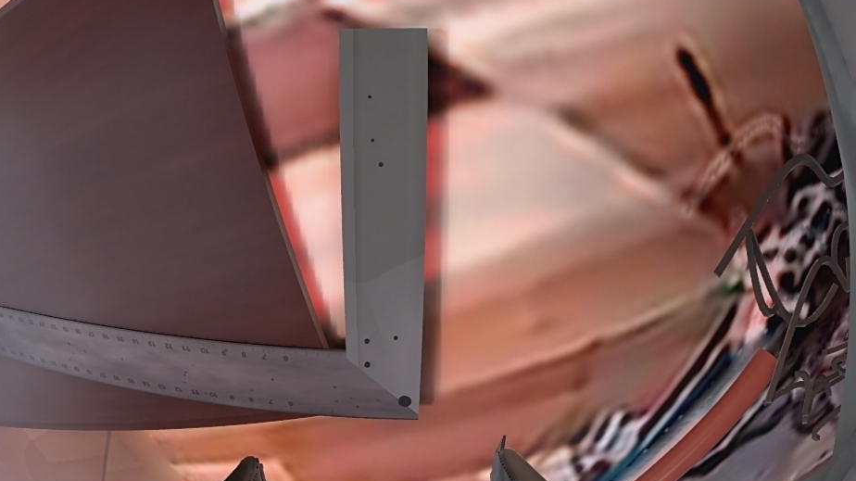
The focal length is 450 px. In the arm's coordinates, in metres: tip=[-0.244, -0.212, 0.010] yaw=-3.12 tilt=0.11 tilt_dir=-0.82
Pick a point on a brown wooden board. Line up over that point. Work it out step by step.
Brown wooden board: at (121, 154)
Spot straight below the gripper: (393, 304)
Gap right in the picture ≈ -0.120 m
Gap up in the picture ≈ 0.063 m
Picture right, in the arm's axes = (cos(yaw), sin(yaw)) = (cos(-3.12), sin(-3.12)) = (-1.000, -0.022)
Picture up, in the arm's axes = (-sin(yaw), cos(yaw)) = (0.022, -1.000)
Move = gap right · picture right + gap up · picture up = -0.120 · (-1.000, -0.022) + 0.063 · (0.022, -1.000) = (0.121, -0.060) m
Goal = tip + move = (-0.244, -0.212) + (0.121, -0.060) = (-0.123, -0.272) m
Length of the move = √(0.121² + (-0.060)²) = 0.135 m
Already lined up (within 0.02 m)? 0.135 ≥ 0.02, so no
